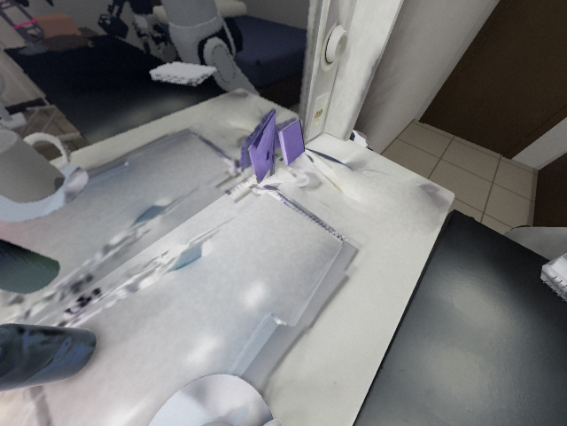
> So how far away from us is the dark blue bottle at x=31, y=365 in this picture, in inches?
Close to 6.7 inches.
> How far into the scene is the surface at x=200, y=414, counting from the camera, in inches?
Looks like 8.1 inches.
> Could you check which is nearer to the camera, the purple folded paper at x=264, y=144 or the surface at x=182, y=409?
The surface at x=182, y=409 is nearer.
> Find the distance between the surface at x=261, y=161 and the camera. In inches, please.
Close to 15.1 inches.
